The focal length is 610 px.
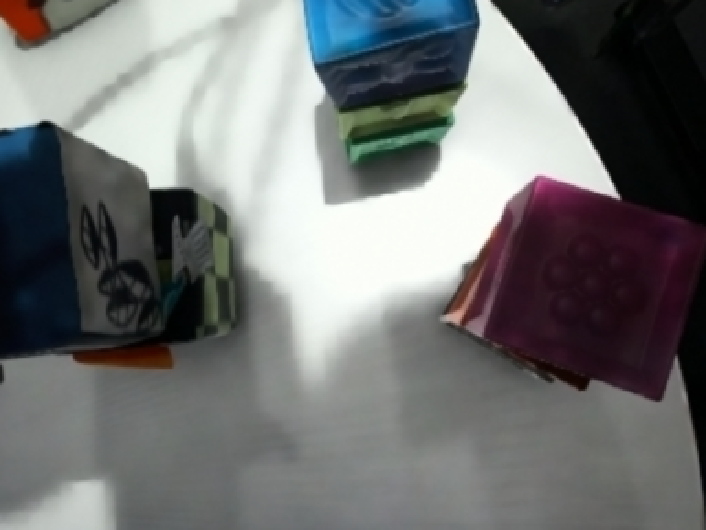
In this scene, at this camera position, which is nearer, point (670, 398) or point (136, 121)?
point (670, 398)

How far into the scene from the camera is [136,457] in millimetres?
356

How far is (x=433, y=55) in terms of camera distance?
22.2 centimetres

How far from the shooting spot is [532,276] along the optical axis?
195mm

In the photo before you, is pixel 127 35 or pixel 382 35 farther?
pixel 127 35

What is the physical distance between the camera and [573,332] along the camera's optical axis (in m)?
0.193

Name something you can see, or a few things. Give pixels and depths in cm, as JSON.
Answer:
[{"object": "magenta block", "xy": [574, 246], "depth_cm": 19.4}, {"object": "yellow green block", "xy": [450, 94], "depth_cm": 27.0}]

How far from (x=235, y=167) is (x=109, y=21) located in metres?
0.128

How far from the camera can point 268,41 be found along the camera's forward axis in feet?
1.210

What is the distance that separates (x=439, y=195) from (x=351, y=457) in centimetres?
15.7

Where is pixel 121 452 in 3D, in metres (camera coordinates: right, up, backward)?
(-0.137, -0.111, -0.357)

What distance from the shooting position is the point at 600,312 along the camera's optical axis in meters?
0.191

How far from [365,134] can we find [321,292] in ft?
0.323

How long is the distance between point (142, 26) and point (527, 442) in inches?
13.22

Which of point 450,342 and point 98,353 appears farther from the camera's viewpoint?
point 450,342

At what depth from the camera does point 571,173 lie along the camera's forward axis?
1.154 feet

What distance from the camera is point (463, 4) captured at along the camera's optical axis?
0.199 m

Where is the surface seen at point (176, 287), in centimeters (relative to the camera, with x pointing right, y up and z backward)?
(-7.8, -1.0, -26.8)
